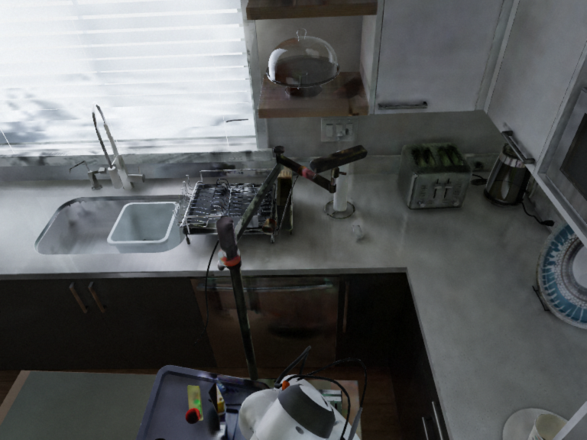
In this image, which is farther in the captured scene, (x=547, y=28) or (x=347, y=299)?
(x=347, y=299)

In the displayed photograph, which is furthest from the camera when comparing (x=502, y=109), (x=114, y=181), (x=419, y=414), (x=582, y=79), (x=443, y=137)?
(x=443, y=137)

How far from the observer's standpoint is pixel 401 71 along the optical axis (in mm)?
1462

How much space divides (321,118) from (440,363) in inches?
45.91

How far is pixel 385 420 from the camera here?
6.845 ft

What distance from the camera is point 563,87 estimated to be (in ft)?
3.522

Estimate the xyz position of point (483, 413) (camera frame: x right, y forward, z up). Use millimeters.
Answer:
(548, 1201, -559)

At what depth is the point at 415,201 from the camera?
1.852 metres

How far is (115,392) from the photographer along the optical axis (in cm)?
144.6

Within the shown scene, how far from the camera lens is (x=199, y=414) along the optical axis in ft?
3.732

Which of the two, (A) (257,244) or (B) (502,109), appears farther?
(A) (257,244)

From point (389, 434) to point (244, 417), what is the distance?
155.0 cm

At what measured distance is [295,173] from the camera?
6.977 feet

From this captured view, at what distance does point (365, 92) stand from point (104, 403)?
4.811ft

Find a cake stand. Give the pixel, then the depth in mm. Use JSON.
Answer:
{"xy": [312, 90], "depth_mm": 1639}

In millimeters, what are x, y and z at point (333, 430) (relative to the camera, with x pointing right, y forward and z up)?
(89, 928, -469)

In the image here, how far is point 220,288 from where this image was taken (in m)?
1.696

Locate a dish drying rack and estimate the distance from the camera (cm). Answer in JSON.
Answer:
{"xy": [214, 208], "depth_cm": 187.0}

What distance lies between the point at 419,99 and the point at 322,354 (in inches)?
50.86

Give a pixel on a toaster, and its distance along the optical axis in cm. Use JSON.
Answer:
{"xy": [446, 166], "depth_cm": 180.0}
